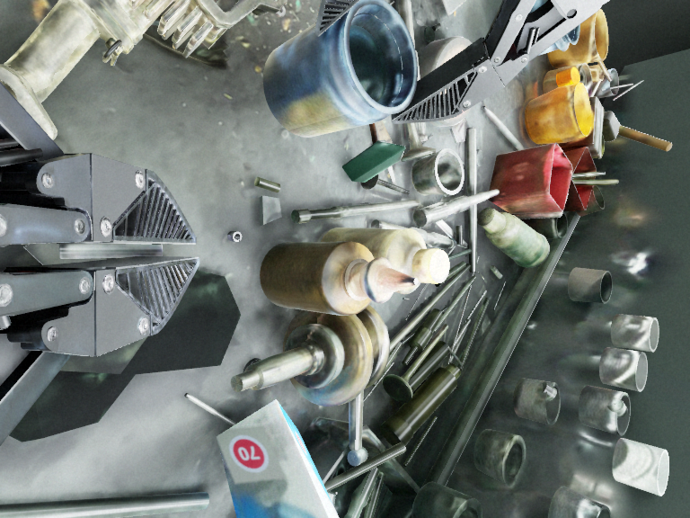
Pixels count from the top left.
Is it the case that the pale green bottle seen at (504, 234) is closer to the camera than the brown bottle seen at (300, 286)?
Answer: No.
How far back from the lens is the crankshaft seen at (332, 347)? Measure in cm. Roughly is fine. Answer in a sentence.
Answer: Relative to the camera, the crankshaft seen at (332, 347) sits at a depth of 35 centimetres.
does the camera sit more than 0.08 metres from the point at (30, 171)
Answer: Yes.
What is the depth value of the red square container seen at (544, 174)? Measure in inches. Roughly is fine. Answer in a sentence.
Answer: From where the picture was taken, the red square container seen at (544, 174) is about 23 inches away.
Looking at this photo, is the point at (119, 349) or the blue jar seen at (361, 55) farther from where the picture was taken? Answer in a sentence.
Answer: Comparing the blue jar seen at (361, 55) and the point at (119, 349), the more distant object is the blue jar seen at (361, 55).
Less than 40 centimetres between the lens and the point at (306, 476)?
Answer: Yes.
